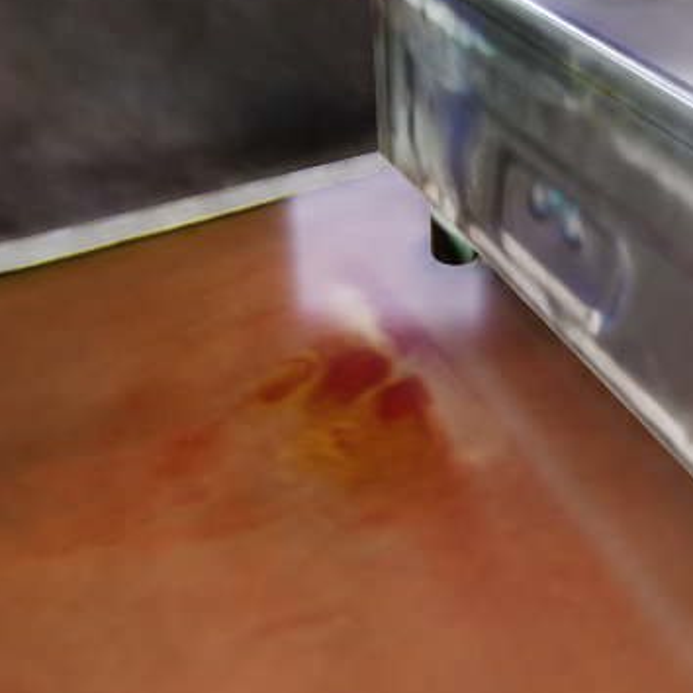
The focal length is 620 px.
* **closer to camera (pixel 500,253 vs pixel 684,251):** pixel 684,251
* **relative depth pixel 394,147 wrt pixel 98,445:** 2.0 inches
* **point-to-point distance pixel 394,147–pixel 468,106:** 2.5 inches
* **pixel 468,106 depth estimate:** 7.9 inches
